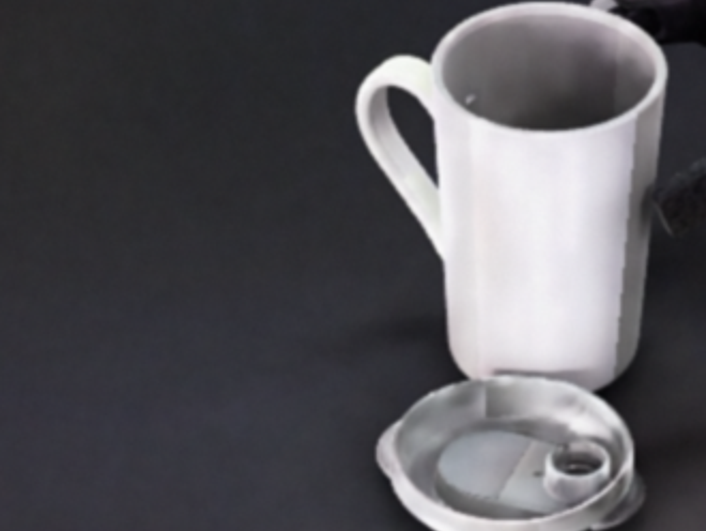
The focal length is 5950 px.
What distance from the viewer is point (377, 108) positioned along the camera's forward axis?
2201mm

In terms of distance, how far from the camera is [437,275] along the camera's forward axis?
2251 millimetres

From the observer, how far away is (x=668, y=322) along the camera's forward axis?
2.227 meters

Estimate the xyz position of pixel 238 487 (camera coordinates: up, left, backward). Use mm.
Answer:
(-80, 41, -2152)

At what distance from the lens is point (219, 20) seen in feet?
7.820

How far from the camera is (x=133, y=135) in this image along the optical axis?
232.2cm

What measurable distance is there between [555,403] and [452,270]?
0.061 meters

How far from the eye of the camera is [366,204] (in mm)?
2286

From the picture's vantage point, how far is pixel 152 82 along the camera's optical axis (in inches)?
92.52

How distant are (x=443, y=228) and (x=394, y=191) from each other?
0.397 ft

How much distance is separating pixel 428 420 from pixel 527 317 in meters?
0.052

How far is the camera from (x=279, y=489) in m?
2.151

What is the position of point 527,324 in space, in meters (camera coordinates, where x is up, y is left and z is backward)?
(-0.021, -0.063, -2.164)

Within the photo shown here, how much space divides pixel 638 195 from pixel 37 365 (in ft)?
0.777
